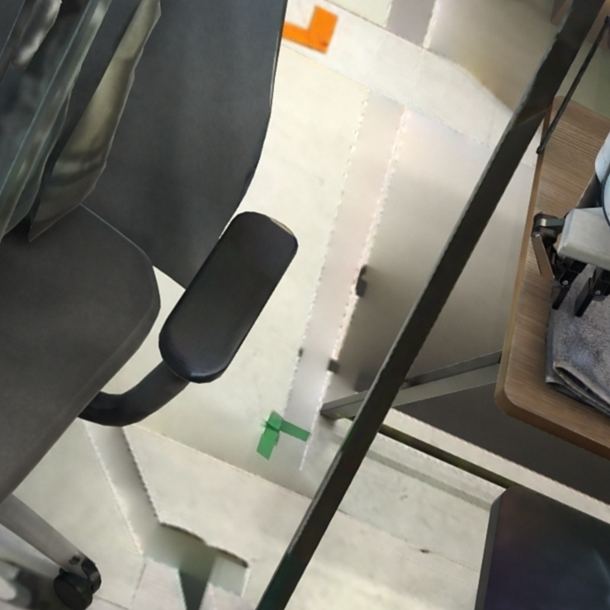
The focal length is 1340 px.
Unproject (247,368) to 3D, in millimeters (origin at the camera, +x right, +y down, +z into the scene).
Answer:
(-88, 96, 2034)

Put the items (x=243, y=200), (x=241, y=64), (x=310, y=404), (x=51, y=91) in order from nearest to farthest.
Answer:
(x=51, y=91) → (x=241, y=64) → (x=310, y=404) → (x=243, y=200)

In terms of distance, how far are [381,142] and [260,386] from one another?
2.001 feet

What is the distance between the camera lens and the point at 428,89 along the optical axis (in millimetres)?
2549

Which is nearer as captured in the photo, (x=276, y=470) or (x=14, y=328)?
(x=14, y=328)

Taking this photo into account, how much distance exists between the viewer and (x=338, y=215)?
228.1cm

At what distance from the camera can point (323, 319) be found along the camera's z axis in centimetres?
214.2

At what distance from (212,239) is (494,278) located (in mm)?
1008

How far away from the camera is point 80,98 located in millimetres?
1483

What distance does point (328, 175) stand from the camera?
2324mm

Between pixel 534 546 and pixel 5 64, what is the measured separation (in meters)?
0.612

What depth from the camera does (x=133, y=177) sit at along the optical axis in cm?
150.2

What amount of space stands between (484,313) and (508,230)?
0.686ft

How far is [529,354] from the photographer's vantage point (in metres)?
1.282

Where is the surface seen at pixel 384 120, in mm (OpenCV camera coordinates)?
(145, -338, 2455)

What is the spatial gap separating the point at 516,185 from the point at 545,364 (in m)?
1.259

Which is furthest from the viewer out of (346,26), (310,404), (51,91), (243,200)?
(346,26)

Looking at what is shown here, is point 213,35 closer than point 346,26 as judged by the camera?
Yes

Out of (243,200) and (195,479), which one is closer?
(195,479)

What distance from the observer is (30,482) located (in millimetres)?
1799

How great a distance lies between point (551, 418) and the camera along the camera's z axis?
4.095ft

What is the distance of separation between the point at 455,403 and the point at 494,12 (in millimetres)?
985

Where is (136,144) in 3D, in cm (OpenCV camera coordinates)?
(-18.5, -17.6, 147.1)
